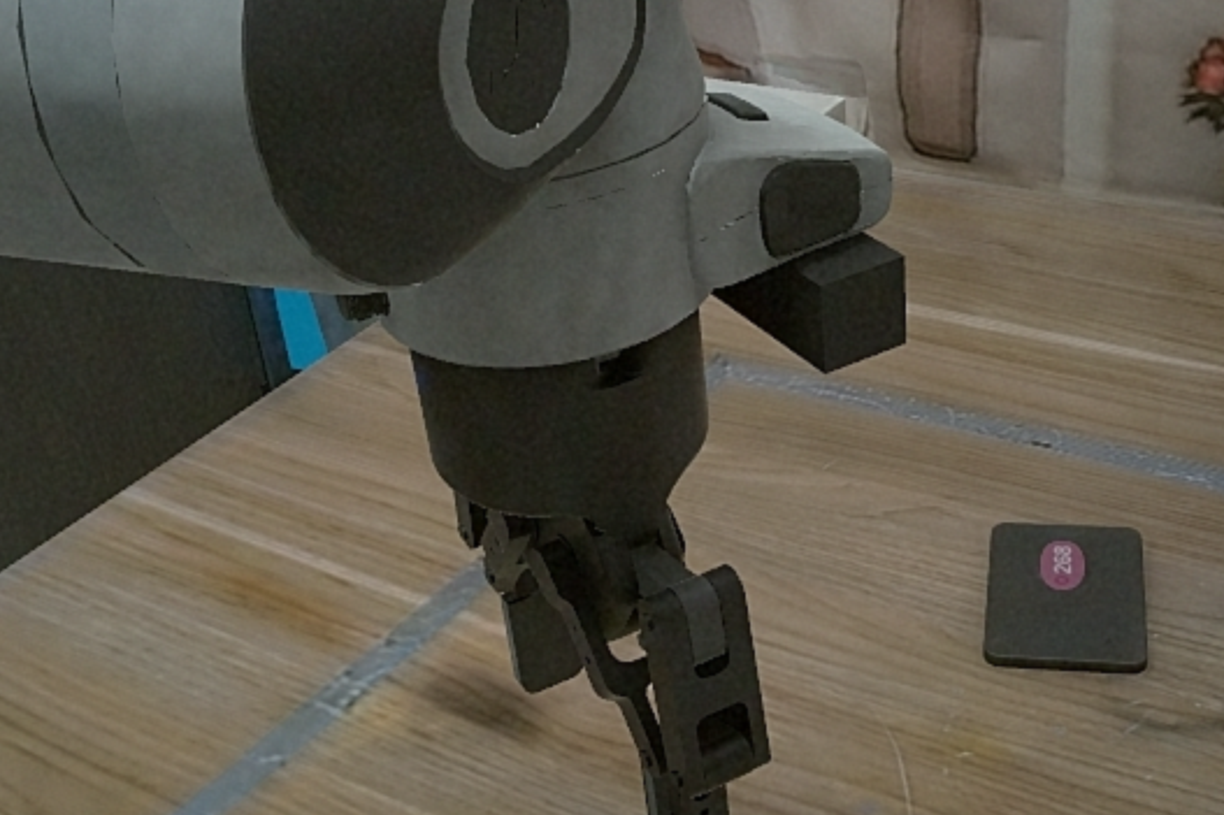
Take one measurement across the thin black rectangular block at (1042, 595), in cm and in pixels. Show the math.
Real size ≈ 6.5 cm
Edges: (987, 593), (1144, 601)
Size in the image = sqrt((1144 - 987)^2 + (601 - 593)^2) = 157 px
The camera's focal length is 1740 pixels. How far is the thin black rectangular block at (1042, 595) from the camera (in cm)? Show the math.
Depth = focal length * real size / size in the image = 1740 * 6.5 / 157 = 72.0 cm
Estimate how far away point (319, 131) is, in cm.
28.0
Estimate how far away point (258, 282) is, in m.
0.32
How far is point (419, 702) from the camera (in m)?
0.74
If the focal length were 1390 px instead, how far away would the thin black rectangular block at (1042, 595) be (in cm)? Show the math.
Depth = focal length * real size / size in the image = 1390 * 6.5 / 157 = 57.5 cm
